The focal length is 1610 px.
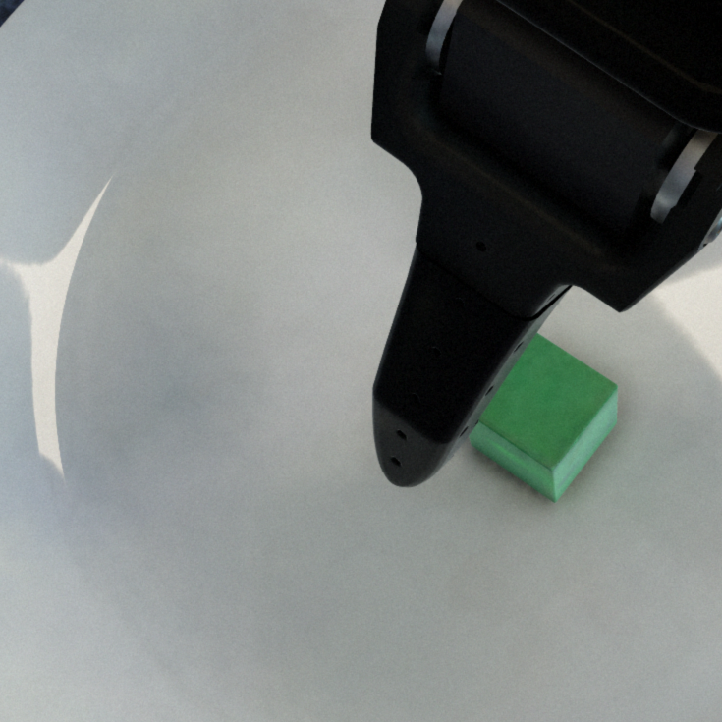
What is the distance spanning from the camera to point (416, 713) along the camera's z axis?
11.54 inches

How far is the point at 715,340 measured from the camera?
311 millimetres

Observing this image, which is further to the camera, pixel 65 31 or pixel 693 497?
pixel 65 31

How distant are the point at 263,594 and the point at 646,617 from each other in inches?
2.81

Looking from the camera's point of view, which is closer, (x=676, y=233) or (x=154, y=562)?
(x=676, y=233)

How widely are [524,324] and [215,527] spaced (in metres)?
0.12

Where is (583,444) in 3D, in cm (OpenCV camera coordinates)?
(4.0, 1.5, 29.2)

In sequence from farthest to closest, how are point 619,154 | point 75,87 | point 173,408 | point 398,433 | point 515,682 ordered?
point 75,87
point 173,408
point 515,682
point 398,433
point 619,154

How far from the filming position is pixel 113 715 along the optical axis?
0.29 metres

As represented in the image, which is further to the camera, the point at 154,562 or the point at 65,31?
the point at 65,31

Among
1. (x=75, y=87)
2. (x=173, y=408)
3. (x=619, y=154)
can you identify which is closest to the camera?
(x=619, y=154)

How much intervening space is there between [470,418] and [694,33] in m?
0.07

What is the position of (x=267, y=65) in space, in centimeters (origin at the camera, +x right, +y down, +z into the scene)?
(-2.0, -6.4, 34.9)

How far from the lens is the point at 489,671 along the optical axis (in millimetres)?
294

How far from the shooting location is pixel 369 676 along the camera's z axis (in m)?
0.30

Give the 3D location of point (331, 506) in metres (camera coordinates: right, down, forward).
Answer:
(-0.006, 0.028, 0.309)

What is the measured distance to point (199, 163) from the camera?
34.3cm

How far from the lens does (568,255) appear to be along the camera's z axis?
200mm

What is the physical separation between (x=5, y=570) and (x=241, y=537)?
46 millimetres

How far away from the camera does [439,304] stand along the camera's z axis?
0.707 feet

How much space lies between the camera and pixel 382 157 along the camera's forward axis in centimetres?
33.6

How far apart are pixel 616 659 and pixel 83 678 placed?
0.10m

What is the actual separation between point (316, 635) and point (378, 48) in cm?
13.5
